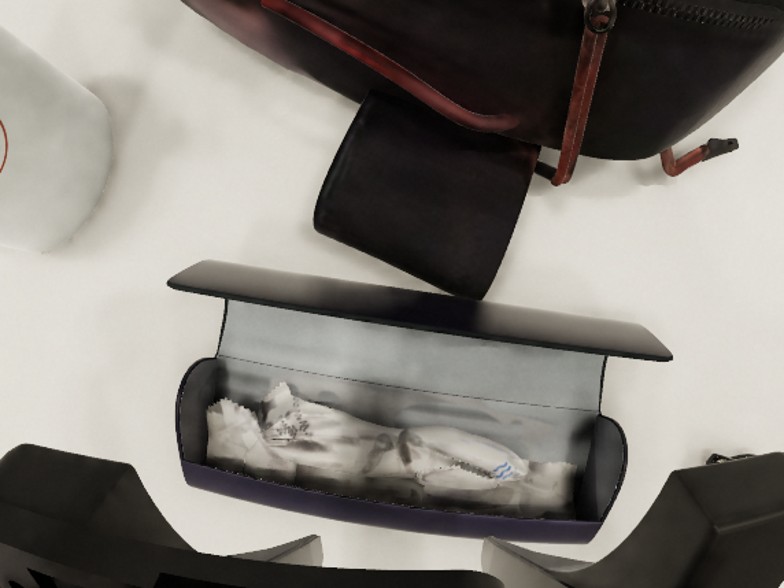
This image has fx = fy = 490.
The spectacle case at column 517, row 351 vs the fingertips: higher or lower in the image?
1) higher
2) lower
1)
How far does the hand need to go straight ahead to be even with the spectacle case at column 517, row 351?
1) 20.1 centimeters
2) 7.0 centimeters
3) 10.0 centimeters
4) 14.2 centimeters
2)
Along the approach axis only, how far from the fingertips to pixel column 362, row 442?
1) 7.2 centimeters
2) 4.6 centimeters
2)
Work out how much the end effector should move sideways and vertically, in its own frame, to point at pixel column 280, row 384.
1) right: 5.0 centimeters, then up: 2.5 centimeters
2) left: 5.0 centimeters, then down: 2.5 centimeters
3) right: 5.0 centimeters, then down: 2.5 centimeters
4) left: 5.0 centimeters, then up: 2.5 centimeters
4)
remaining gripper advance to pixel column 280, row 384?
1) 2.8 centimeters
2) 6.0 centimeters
2)
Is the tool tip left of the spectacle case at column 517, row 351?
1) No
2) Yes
2)
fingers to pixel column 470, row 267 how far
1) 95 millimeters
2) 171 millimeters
1)
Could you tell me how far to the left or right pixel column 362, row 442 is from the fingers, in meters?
Left: 0.016 meters.
